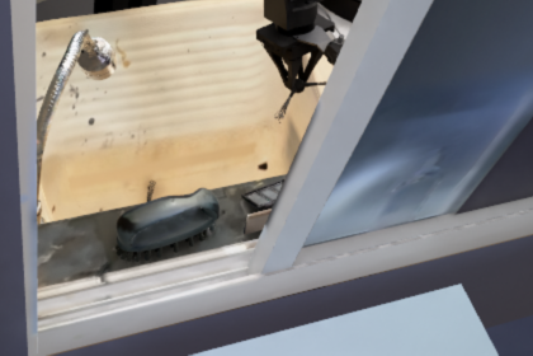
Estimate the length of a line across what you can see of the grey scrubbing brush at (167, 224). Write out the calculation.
Physical size ≈ 13.0 cm
Endpoints: (116, 242), (219, 207)
Apparent size = √((219 - 116)² + (242 - 207)²) = 109 px
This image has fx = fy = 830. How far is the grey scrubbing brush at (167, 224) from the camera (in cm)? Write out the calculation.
Distance = focal length · physical size / apparent size = 830 · 13.0 / 109 = 99.0 cm
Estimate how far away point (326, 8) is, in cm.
147.0
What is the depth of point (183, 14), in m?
1.378
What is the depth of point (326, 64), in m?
1.354
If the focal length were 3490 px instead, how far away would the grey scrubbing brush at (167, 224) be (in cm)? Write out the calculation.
Distance = focal length · physical size / apparent size = 3490 · 13.0 / 109 = 416.2 cm
